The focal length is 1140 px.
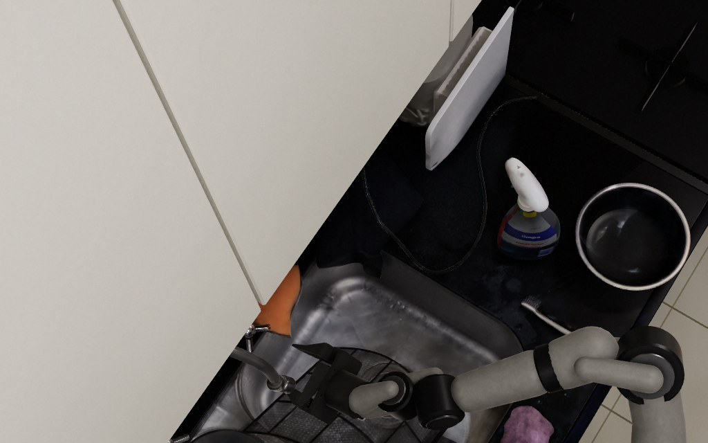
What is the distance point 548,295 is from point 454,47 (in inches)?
16.62

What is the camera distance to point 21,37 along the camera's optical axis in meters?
0.530

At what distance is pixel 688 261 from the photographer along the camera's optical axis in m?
2.765

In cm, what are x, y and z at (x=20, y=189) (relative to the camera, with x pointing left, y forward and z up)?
(17.6, 60.1, 1.7)

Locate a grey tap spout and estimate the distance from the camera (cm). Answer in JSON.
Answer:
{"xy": [278, 383], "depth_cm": 154.2}

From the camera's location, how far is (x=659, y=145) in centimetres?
190.9

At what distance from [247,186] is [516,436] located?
95.9 cm

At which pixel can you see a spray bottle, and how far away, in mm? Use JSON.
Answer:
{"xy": [540, 237], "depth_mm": 1740}

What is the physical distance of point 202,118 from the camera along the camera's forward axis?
0.754 m

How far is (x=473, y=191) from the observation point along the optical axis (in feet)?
6.217

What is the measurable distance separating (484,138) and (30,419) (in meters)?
1.270

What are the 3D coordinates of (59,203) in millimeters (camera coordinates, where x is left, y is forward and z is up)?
(167, 645, 10)

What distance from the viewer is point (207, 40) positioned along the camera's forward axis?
0.700 meters

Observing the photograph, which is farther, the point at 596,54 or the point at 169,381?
the point at 596,54

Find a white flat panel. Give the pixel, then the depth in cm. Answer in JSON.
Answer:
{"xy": [442, 139], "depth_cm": 179.3}

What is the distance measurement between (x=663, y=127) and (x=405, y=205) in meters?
0.457

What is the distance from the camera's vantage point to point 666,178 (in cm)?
188.2

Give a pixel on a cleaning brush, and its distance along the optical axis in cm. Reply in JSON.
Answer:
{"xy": [529, 306], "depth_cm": 180.8}

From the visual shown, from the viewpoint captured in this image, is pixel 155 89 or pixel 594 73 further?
pixel 594 73

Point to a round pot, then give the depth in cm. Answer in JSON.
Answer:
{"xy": [633, 238], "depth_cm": 183.8}

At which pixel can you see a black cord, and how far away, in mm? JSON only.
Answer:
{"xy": [484, 199], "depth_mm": 1876}

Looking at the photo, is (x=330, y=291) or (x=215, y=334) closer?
(x=215, y=334)

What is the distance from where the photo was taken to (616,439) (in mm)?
2625
